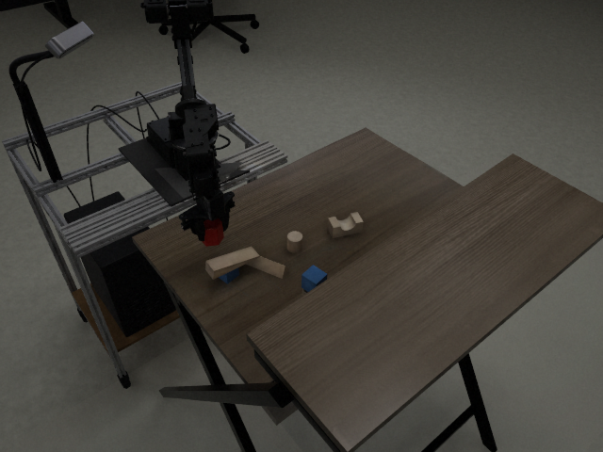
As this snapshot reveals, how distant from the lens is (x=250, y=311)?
33.86 inches

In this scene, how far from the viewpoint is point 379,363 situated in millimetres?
642

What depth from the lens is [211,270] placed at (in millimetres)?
865

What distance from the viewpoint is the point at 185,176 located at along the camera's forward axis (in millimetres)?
1108

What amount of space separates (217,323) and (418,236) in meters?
0.354

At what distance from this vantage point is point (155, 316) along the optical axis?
1.480m

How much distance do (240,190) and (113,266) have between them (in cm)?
42.1

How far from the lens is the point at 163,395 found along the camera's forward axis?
1481 mm

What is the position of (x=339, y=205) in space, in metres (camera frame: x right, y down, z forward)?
(0.079, -0.042, 1.059)

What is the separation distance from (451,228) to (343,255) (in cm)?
21.8

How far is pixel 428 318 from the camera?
69.3 cm

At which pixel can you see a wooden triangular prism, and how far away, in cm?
[263,266], 92.2 cm

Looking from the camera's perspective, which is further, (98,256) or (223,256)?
(98,256)

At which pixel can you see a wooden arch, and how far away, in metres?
(335, 226), 0.973 metres

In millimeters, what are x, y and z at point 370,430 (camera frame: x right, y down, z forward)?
(78, 231, 579)

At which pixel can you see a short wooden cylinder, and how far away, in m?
(291, 236), 0.946 m

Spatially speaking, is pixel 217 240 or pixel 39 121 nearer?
pixel 217 240

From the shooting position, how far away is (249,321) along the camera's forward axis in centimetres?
84.5

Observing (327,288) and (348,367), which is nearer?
(348,367)

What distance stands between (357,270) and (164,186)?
52.1cm
